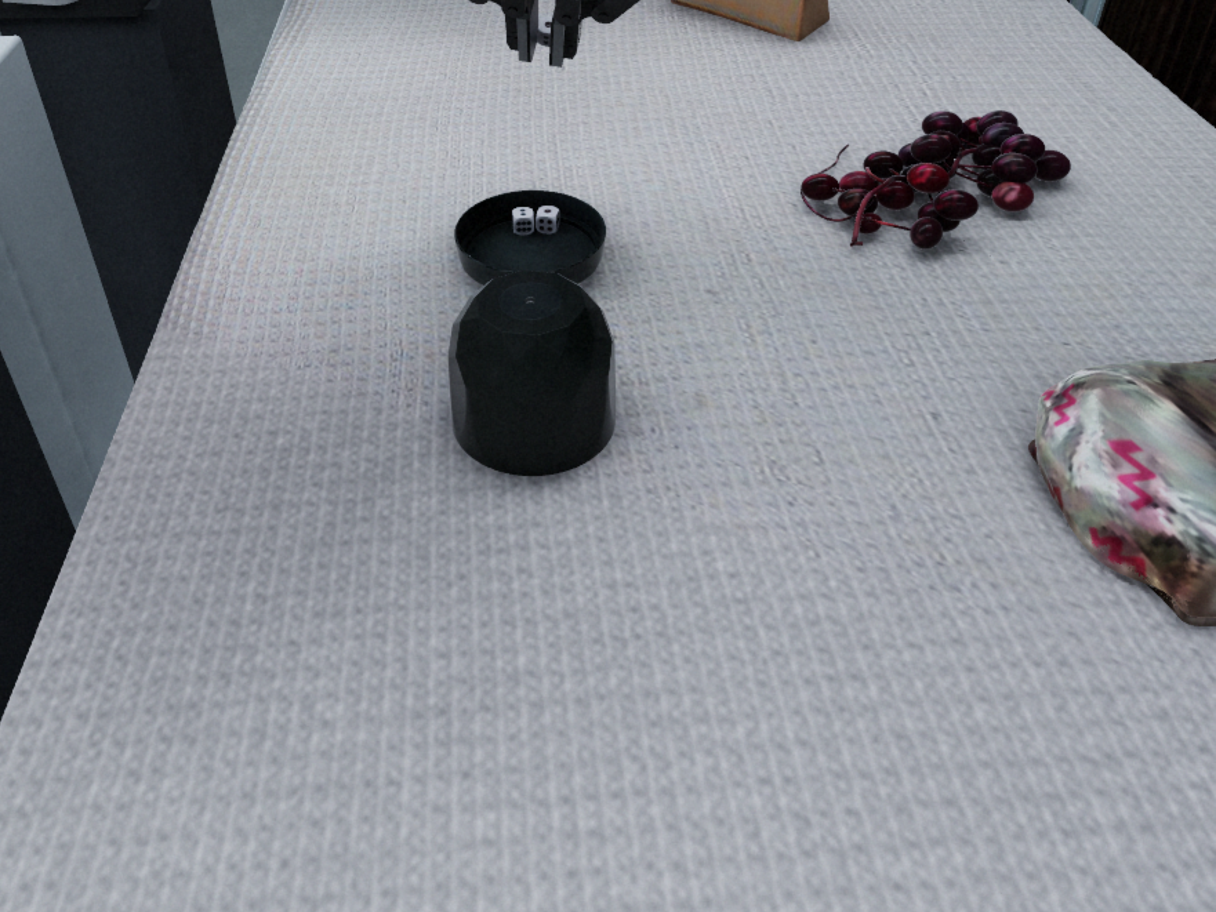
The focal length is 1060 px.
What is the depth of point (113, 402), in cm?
93.5
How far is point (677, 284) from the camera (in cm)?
55.7
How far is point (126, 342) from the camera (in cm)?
112.5
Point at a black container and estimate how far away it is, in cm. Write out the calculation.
Location: (556, 398)
Edge pixels: (531, 270), (531, 476)
Apparent size = 476 - 270 = 206 px
Actual size: about 8.7 cm
Depth = focal length * actual size / apparent size = 1060 * 8.7 / 206 = 44.8 cm
